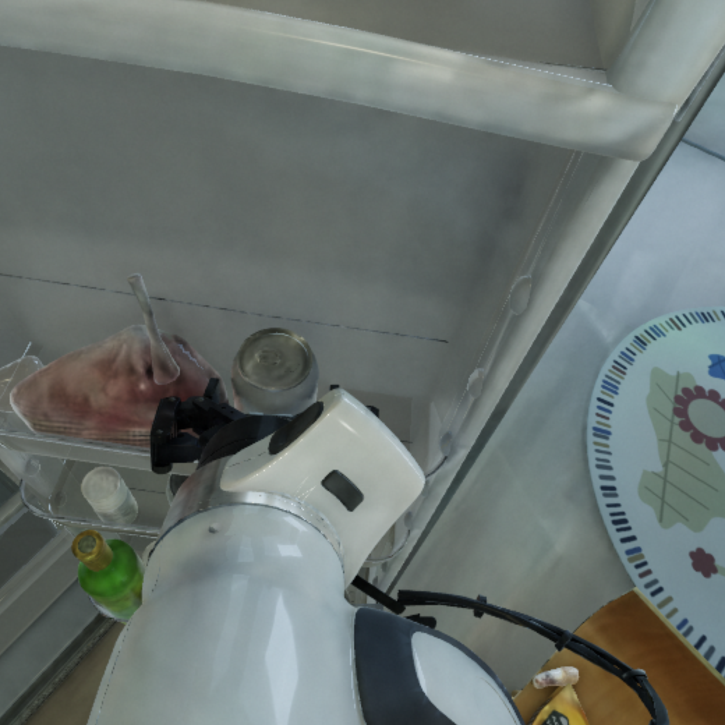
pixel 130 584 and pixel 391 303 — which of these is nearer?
pixel 391 303

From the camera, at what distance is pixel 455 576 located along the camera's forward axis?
1557mm

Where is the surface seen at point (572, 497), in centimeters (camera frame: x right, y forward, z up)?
(60.2, 172.1, -38.5)

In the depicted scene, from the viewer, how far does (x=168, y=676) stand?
17.2 centimetres

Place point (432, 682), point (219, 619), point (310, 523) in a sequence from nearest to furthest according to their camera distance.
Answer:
point (219, 619), point (432, 682), point (310, 523)

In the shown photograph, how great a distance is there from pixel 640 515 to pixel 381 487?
1.673 meters

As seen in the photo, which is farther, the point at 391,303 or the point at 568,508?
the point at 568,508

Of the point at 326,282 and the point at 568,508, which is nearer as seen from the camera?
the point at 326,282

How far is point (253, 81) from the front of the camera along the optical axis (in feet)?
0.592

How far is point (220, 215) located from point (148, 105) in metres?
0.084

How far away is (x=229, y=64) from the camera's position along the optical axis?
17.6 cm

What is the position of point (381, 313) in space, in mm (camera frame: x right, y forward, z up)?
(15, 468, 40)

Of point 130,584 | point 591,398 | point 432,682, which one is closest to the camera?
point 432,682

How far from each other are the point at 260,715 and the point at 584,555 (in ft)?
5.411

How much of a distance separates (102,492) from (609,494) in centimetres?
152.6

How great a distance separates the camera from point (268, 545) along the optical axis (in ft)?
0.764

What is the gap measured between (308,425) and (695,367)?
2.111m

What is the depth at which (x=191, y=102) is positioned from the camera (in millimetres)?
328

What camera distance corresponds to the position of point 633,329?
2105 mm

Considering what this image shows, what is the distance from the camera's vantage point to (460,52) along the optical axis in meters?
0.177

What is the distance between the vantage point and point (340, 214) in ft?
1.267

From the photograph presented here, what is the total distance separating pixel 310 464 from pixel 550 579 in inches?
59.51

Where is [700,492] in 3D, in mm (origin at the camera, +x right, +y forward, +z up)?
(994, 1768, -382)
